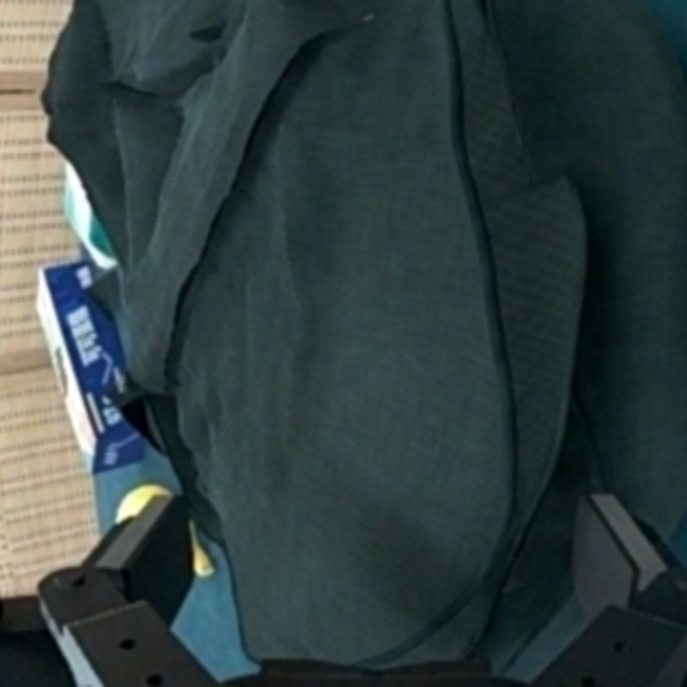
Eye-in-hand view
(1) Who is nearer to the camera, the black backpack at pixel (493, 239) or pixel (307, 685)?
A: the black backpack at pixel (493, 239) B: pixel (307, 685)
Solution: B
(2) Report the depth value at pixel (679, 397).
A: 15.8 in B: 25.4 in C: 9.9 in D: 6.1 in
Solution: D
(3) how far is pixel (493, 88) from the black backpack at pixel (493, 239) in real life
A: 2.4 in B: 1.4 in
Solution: B
